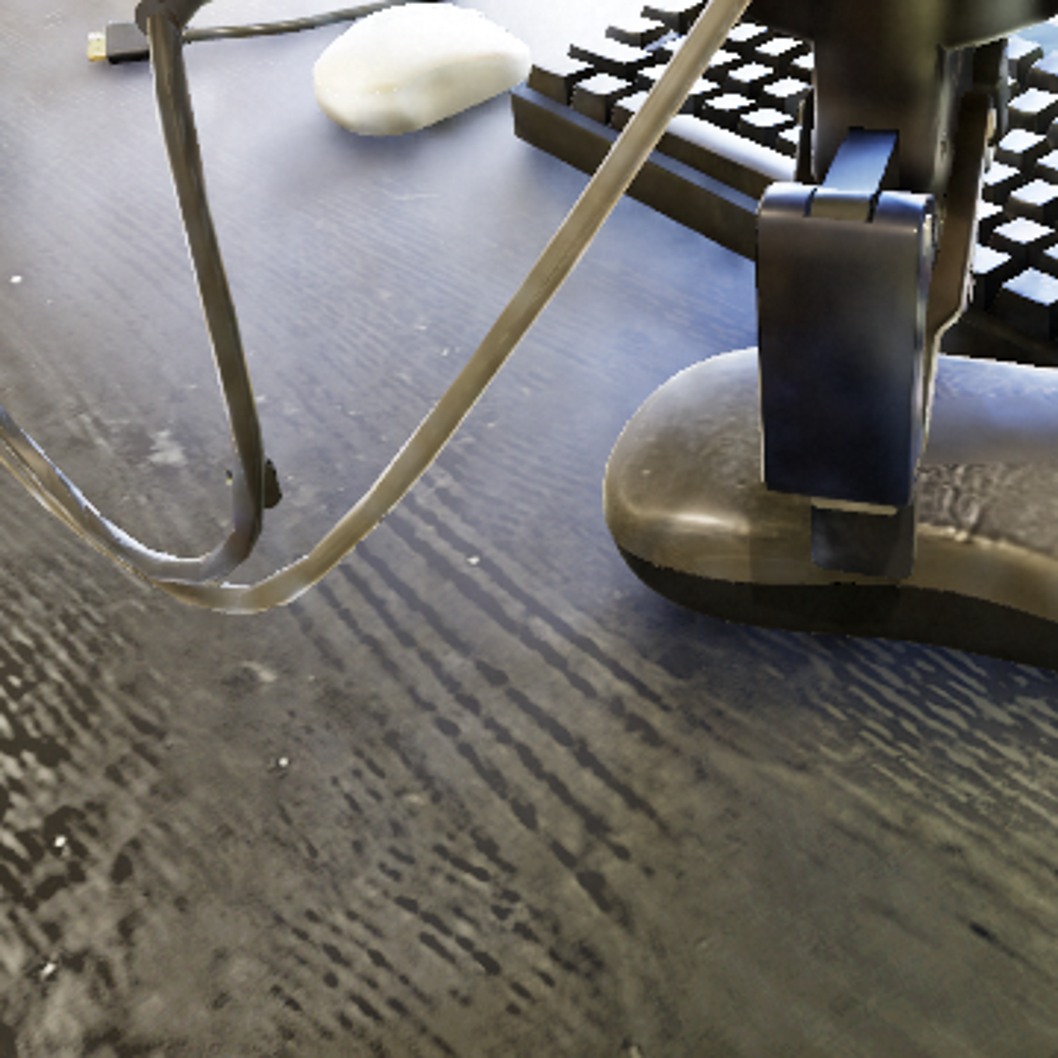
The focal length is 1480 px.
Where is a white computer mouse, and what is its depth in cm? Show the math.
Position in the image: (427, 72)
Opposite edges: (317, 105), (502, 26)
Size in the image = √((502 − 317)² + (105 − 26)²) = 201 px
Physical size ≈ 8.6 cm
Depth = focal length × physical size / size in the image = 1480 × 8.6 / 201 = 63.3 cm
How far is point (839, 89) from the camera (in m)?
0.25
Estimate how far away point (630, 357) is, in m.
0.47
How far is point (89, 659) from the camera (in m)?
0.39
